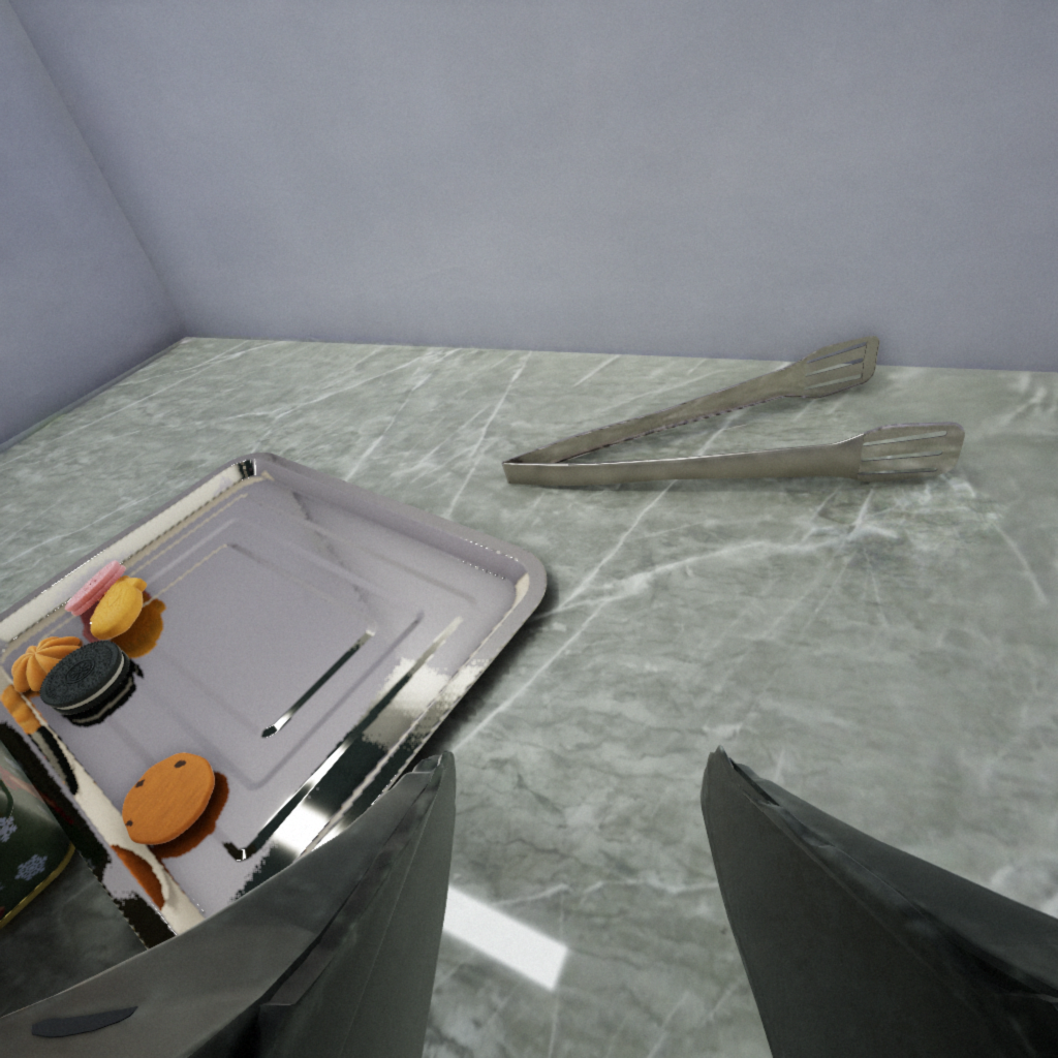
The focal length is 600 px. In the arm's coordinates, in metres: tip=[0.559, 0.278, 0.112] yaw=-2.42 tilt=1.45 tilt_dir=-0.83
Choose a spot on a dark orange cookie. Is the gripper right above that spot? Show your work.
Dark orange cookie: pixel (176, 791)
Spot straight below the gripper: (644, 986)
Offset right in the picture ≈ -0.218 m
Offset up in the picture ≈ 0.084 m
Picture right, in the arm's axes = (cos(yaw), sin(yaw)) = (cos(-2.42), sin(-2.42)) = (-0.751, -0.661)
Picture up, in the arm's axes = (-sin(yaw), cos(yaw)) = (0.661, -0.751)
Move = offset right * picture right + offset up * picture up = -0.218 * (-0.751, -0.661) + 0.084 * (0.661, -0.751) = (0.219, 0.081) m
Target = tip + move = (0.559, 0.278) + (0.219, 0.081) = (0.778, 0.359) m
Distance to move = sqrt(0.219^2 + 0.081^2) = 0.233 m
Lined up (within 0.02 m)? 0.233 >= 0.02, so no
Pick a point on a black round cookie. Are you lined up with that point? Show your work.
Black round cookie: pixel (102, 662)
Spot straight below the gripper: (644, 986)
Offset right in the picture ≈ -0.309 m
Offset up in the picture ≈ 0.172 m
Picture right, in the arm's axes = (cos(yaw), sin(yaw)) = (cos(-2.42), sin(-2.42)) = (-0.751, -0.661)
Picture up, in the arm's axes = (-sin(yaw), cos(yaw)) = (0.661, -0.751)
Move = offset right * picture right + offset up * picture up = -0.309 * (-0.751, -0.661) + 0.172 * (0.661, -0.751) = (0.346, 0.075) m
Target = tip + move = (0.559, 0.278) + (0.346, 0.075) = (0.905, 0.353) m
Distance to move = sqrt(0.346^2 + 0.075^2) = 0.354 m
Lined up (within 0.02 m)? 0.354 >= 0.02, so no
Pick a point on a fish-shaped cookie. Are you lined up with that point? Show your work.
Fish-shaped cookie: pixel (111, 605)
Spot straight below the gripper: (644, 986)
Offset right in the picture ≈ -0.320 m
Offset up in the picture ≈ 0.213 m
Picture right, in the arm's axes = (cos(yaw), sin(yaw)) = (cos(-2.42), sin(-2.42)) = (-0.751, -0.661)
Picture up, in the arm's axes = (-sin(yaw), cos(yaw)) = (0.661, -0.751)
Move = offset right * picture right + offset up * picture up = -0.320 * (-0.751, -0.661) + 0.213 * (0.661, -0.751) = (0.381, 0.052) m
Target = tip + move = (0.559, 0.278) + (0.381, 0.052) = (0.940, 0.330) m
Distance to move = sqrt(0.381^2 + 0.052^2) = 0.385 m
Lined up (within 0.02 m)? 0.385 >= 0.02, so no
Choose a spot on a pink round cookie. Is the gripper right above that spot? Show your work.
Pink round cookie: pixel (103, 584)
Spot straight below the gripper: (644, 986)
Offset right in the picture ≈ -0.338 m
Offset up in the picture ≈ 0.235 m
Picture right, in the arm's axes = (cos(yaw), sin(yaw)) = (cos(-2.42), sin(-2.42)) = (-0.751, -0.661)
Picture up, in the arm's axes = (-sin(yaw), cos(yaw)) = (0.661, -0.751)
Move = offset right * picture right + offset up * picture up = -0.338 * (-0.751, -0.661) + 0.235 * (0.661, -0.751) = (0.409, 0.047) m
Target = tip + move = (0.559, 0.278) + (0.409, 0.047) = (0.968, 0.325) m
Distance to move = sqrt(0.409^2 + 0.047^2) = 0.412 m
Lined up (within 0.02 m)? 0.412 >= 0.02, so no
